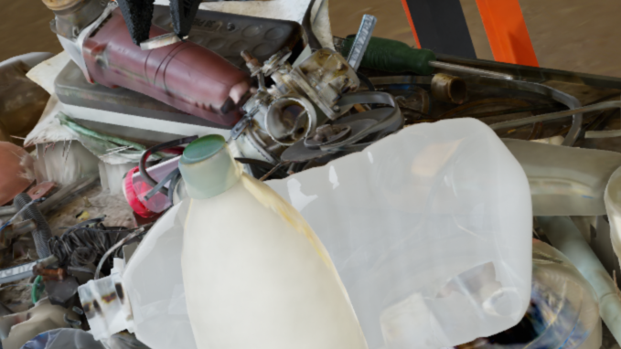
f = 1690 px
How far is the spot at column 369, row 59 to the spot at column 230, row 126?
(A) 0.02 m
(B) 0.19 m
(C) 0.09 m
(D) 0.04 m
B
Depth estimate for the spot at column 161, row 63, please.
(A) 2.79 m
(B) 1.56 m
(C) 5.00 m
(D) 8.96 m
B
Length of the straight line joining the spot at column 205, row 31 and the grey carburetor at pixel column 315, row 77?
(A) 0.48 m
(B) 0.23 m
B
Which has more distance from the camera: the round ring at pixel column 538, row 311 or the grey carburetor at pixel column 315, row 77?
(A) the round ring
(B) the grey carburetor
B
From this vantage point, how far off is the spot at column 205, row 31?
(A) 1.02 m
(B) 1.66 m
B
